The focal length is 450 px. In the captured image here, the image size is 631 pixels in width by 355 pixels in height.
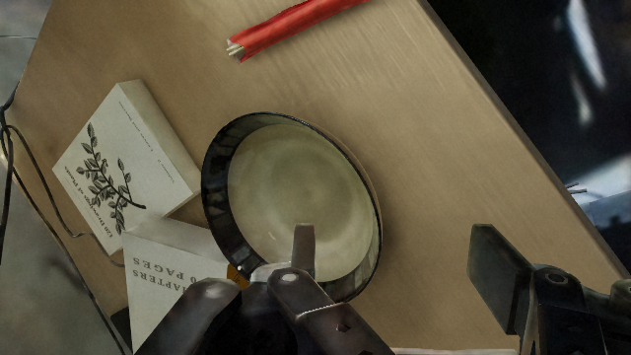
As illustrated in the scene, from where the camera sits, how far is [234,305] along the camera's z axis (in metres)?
0.111

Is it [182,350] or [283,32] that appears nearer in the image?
[182,350]

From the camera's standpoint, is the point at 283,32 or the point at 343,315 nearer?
the point at 343,315

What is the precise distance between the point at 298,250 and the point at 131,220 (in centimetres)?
52.1

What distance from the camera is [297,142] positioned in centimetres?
43.8

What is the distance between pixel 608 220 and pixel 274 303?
3.447 ft

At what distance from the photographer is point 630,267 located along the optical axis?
2.497 feet

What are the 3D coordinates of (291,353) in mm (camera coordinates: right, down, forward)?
(-7, 47, 120)

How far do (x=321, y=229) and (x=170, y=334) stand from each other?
373 mm

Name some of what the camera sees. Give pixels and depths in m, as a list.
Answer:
- white book (128, 154): 0.552 m

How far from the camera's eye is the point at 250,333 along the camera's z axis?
114 mm

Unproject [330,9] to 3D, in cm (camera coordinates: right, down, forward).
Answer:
(1.3, -14.5, 38.4)

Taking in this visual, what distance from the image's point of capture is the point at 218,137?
429 mm

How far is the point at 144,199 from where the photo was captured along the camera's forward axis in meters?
0.570

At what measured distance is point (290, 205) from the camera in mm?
478

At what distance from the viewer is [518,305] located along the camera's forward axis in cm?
13.1

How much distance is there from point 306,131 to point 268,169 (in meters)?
0.080
